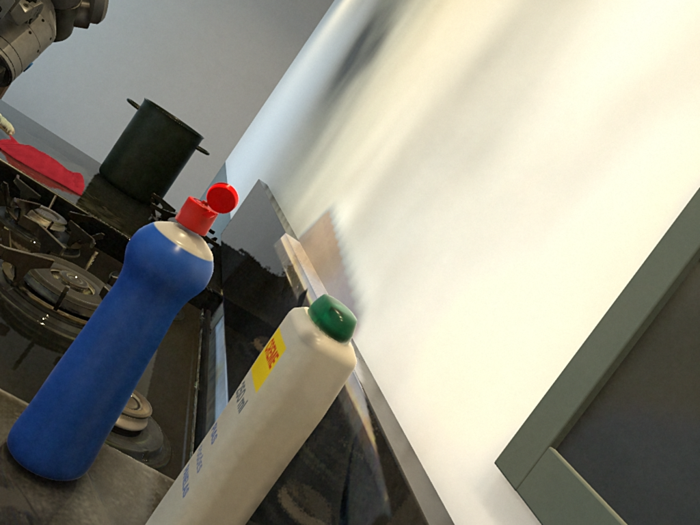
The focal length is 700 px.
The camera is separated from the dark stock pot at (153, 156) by 67 inches.
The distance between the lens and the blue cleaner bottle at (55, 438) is 21 inches.
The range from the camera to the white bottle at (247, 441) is 17 inches.
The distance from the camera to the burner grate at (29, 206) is 45 inches.
